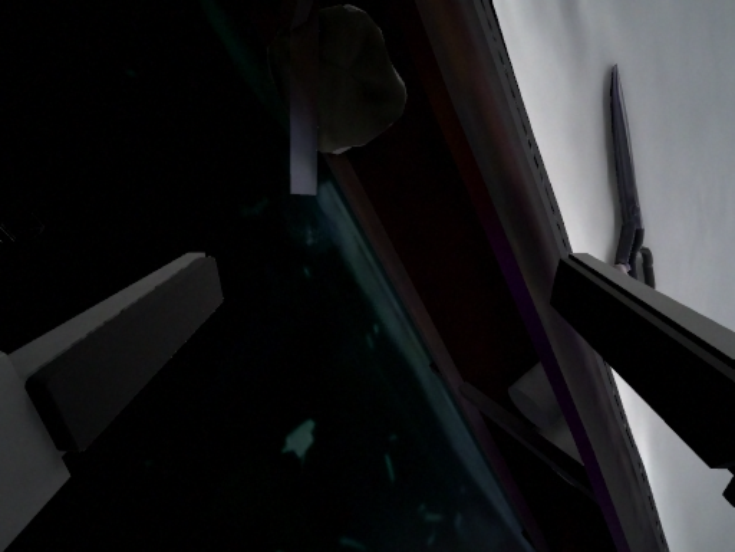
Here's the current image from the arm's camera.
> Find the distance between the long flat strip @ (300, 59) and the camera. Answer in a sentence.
The long flat strip @ (300, 59) has a depth from the camera of 734 mm.
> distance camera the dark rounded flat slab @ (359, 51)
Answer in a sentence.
Measured from the camera, the dark rounded flat slab @ (359, 51) is 786 mm away.
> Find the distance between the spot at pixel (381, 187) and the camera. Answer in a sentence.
The spot at pixel (381, 187) appears at a camera distance of 981 mm.
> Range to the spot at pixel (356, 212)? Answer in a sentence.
The spot at pixel (356, 212) is at a depth of 984 mm.
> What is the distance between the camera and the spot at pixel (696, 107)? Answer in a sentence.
Seen from the camera, the spot at pixel (696, 107) lies at a depth of 421 mm.
